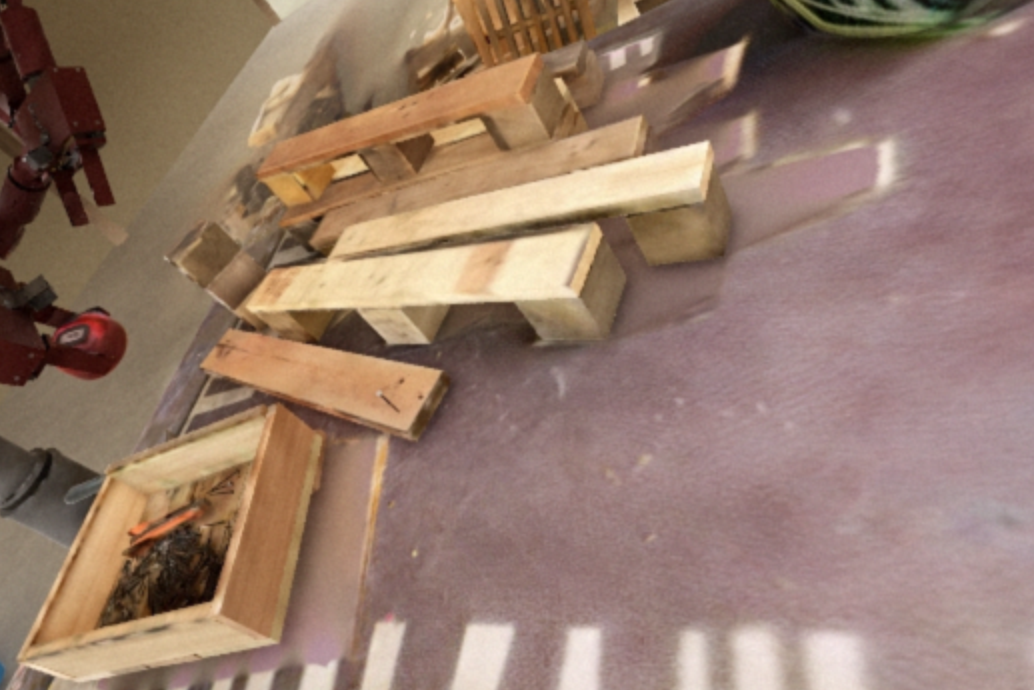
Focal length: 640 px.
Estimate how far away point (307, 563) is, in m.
0.707
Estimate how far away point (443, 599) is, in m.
0.586
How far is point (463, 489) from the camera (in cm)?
65.5
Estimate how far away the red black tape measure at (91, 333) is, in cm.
71.9
